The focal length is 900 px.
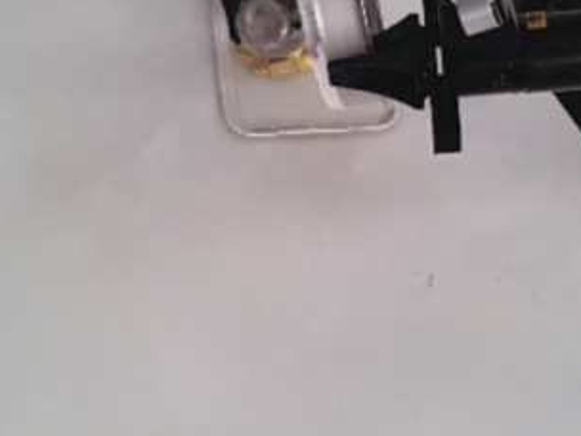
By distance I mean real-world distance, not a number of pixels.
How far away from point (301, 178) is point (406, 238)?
0.126m

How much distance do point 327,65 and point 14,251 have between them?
0.377 meters

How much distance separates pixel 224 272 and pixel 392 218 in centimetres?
18.1

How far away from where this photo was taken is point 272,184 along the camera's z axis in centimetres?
92.5

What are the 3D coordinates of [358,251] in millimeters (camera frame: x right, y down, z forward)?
(67, 32, 882)

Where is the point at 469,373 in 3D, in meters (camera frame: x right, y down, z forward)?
(0.161, 0.140, 0.811)

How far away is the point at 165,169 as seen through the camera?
92.6 cm

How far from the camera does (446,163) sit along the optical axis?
3.150 feet

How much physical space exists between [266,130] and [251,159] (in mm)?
36

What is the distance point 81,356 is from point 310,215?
26.0 cm

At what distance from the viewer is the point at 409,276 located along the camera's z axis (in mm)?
869

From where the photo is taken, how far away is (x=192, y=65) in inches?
40.12

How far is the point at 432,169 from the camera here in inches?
37.55

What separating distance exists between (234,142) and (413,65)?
0.365 m

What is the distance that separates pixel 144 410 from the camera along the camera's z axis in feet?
2.523

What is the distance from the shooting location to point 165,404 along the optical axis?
2.538ft

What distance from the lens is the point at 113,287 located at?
838mm

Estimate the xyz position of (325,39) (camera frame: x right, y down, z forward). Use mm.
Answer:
(26, -129, 644)
